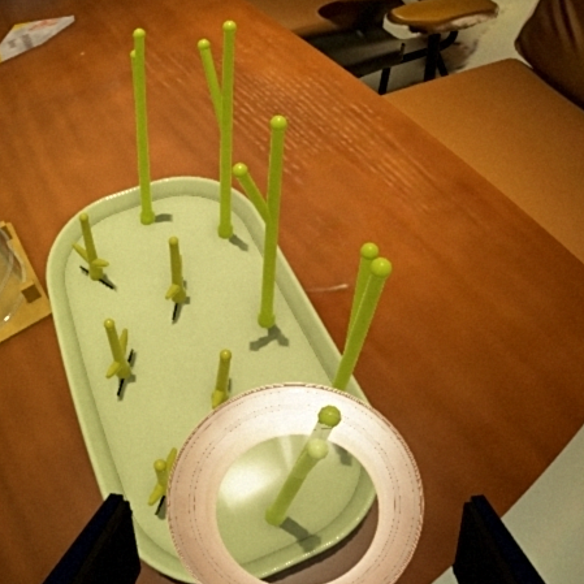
finger-to-drying rack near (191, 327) gap (cm): 22.7
finger-to-clear plastic cup near (333, 494) gap (cm): 1.8
finger-to-yellow cup holder near (38, 306) gap (cm): 31.0
finger-to-spot at pixel (263, 336) gap (cm): 21.7
